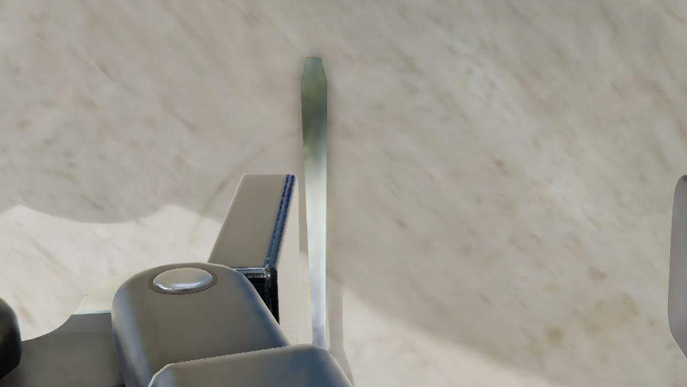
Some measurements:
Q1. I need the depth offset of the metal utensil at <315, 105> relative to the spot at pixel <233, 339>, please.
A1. Approx. 22.9 centimeters

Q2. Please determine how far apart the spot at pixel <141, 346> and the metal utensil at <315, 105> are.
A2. Approx. 23.3 centimeters

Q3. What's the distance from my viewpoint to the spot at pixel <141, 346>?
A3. Approx. 7.7 centimeters

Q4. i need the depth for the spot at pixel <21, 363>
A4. Approx. 8.7 centimeters

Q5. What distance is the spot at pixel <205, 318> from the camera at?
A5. Approx. 8.1 centimeters

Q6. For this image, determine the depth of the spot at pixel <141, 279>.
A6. Approx. 8.8 centimeters

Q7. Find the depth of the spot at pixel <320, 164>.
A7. Approx. 31.4 centimeters

